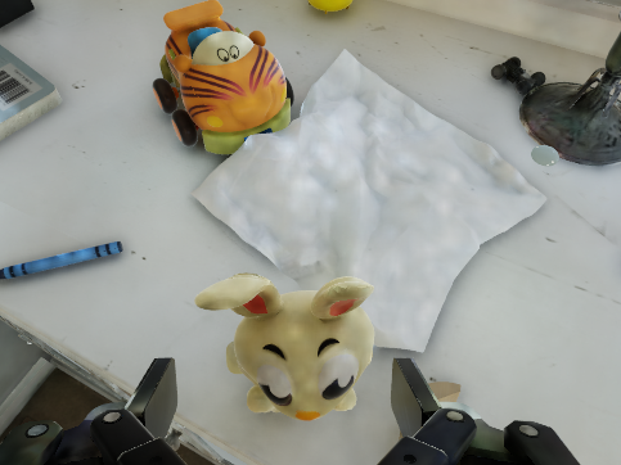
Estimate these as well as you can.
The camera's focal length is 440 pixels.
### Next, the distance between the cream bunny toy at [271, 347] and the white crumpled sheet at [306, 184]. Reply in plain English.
16.4 cm or so.

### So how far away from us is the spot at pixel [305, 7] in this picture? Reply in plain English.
Roughly 46.2 cm from the viewpoint.

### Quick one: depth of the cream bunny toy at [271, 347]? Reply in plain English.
It's roughly 16.6 cm from the lens.

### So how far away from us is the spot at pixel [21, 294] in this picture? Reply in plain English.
Around 27.4 cm.

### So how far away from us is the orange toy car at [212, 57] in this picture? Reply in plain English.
It's 30.9 cm away.

